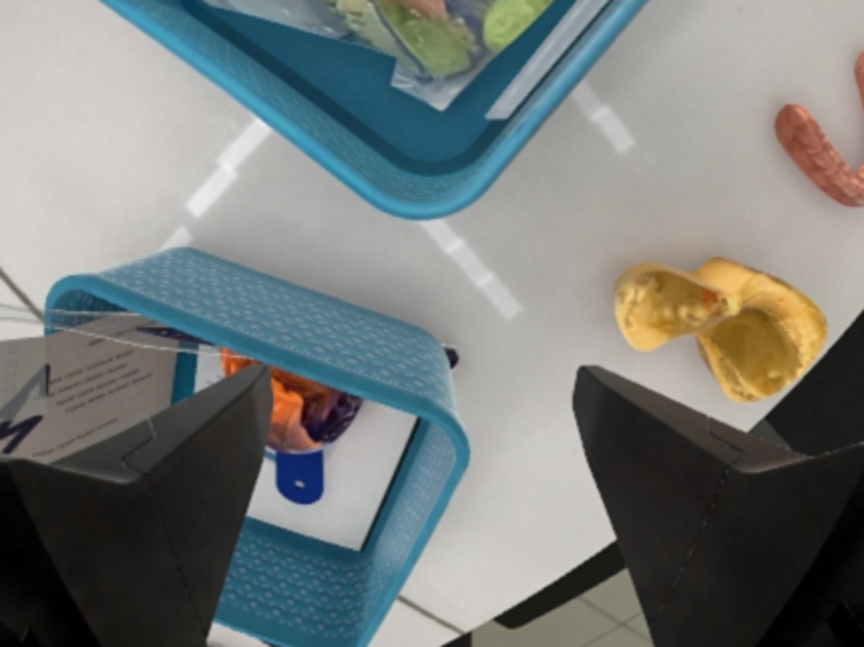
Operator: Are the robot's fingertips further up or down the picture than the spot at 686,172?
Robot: In the picture, the robot's fingertips appear further down.
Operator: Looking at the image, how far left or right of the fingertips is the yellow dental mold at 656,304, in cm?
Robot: Close to 8 cm right.
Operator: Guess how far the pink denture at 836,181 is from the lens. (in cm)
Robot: That's 15 cm.
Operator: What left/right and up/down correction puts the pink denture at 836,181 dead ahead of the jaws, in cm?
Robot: Correction is 17 cm right and 5 cm up.
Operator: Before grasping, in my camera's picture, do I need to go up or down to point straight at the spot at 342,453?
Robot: Nudge it down.
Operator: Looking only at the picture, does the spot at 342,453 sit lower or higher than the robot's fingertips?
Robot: In the picture, the spot at 342,453 appears lower than the robot's fingertips.
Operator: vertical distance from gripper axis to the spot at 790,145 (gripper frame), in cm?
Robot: Approximately 6 cm up.
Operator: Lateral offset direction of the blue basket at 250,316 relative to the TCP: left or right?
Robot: The blue basket at 250,316? left.
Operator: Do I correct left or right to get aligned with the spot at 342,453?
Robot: From what I can see, left.
